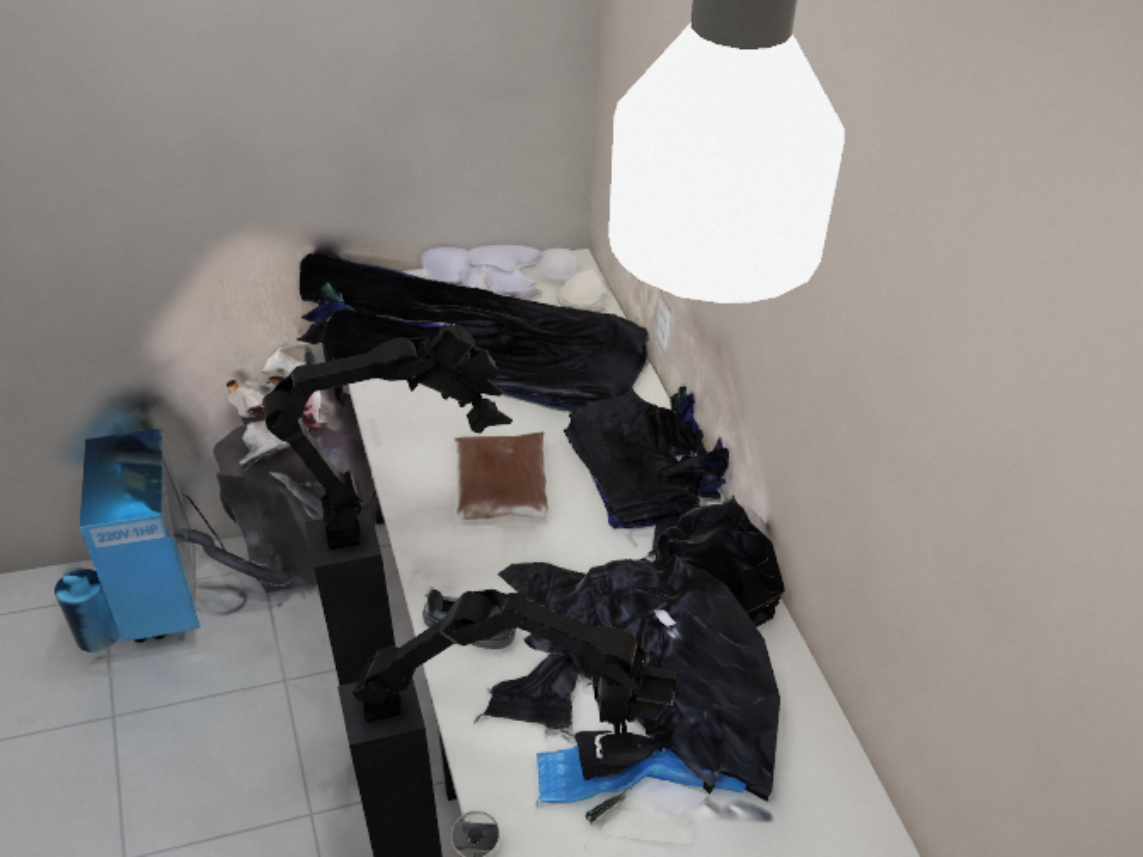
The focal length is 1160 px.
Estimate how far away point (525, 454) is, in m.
2.611
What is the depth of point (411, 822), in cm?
236.7
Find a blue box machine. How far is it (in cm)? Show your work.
Location: (162, 592)
Edges: (81, 495), (200, 627)
Size in pixels = sqrt((200 - 81)**2 + (627 - 495)**2) = 178 px
Physical size ~ 49.3 cm
Distance from the camera = focal length * physical size / size in pixels = 1160 * 49.3 / 178 = 321.3 cm
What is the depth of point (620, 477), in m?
2.567
